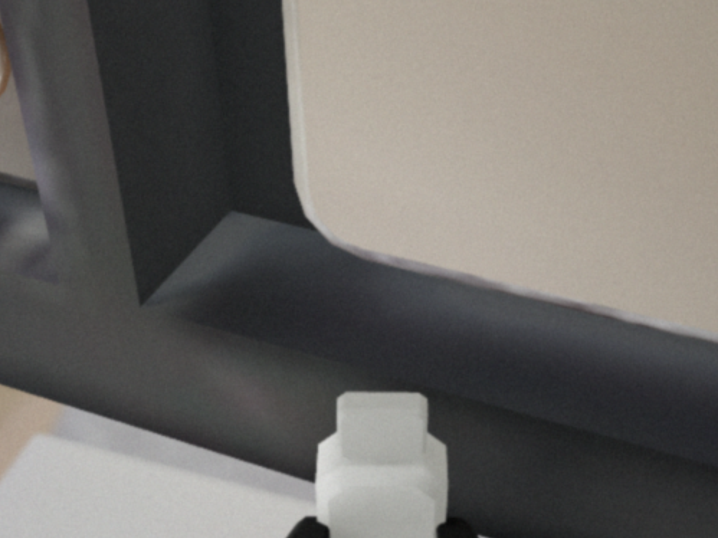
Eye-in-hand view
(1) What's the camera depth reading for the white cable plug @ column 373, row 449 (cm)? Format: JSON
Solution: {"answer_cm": 10.3}
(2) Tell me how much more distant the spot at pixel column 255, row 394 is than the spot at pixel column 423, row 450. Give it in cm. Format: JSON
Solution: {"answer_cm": 2.4}
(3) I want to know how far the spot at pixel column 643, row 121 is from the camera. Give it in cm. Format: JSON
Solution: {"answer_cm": 10.1}
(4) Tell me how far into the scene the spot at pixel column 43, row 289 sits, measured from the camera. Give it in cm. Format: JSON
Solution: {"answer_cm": 13.2}
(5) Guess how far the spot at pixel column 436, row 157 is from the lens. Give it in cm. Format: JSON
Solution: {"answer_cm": 11.3}
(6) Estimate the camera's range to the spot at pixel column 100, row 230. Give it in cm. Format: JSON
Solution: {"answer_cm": 12.2}
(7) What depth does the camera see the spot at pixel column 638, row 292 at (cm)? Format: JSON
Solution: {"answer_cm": 11.3}
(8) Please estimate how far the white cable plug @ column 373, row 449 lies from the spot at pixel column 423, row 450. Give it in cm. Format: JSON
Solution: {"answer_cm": 0.5}
